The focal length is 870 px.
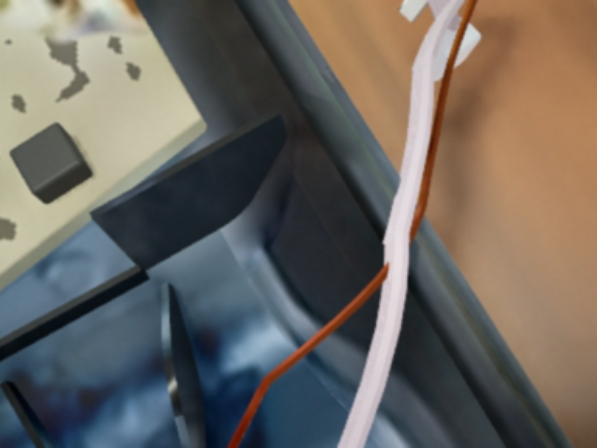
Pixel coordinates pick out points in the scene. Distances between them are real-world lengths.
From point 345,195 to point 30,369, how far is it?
7.8cm

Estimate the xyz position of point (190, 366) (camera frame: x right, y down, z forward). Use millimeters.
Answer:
(-21, 28, 170)

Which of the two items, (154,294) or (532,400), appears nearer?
(532,400)

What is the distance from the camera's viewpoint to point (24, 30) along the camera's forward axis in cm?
20.1

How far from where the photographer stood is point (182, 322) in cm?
17.9

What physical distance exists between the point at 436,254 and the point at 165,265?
70mm

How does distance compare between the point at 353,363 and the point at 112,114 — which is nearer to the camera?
the point at 353,363

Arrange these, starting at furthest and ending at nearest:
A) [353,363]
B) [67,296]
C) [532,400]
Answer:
[67,296], [353,363], [532,400]

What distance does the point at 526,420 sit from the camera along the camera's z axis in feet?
0.43

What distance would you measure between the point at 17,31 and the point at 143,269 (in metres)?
0.06

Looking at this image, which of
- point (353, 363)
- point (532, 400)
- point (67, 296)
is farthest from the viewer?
point (67, 296)

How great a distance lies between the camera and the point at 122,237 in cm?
17.0

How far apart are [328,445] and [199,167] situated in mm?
57

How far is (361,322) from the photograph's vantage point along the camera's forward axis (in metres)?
0.16

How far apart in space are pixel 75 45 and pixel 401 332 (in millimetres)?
100

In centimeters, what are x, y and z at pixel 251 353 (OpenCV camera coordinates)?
(-1.0, 2.6, 17.6)

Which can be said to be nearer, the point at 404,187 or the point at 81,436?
the point at 404,187

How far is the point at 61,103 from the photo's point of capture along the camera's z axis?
0.635 feet

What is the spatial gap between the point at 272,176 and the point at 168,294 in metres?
0.03

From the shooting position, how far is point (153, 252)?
0.18m

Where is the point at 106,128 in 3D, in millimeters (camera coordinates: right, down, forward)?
(-42, -21, 190)

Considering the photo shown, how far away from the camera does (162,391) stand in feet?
0.58

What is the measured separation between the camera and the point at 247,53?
0.17m
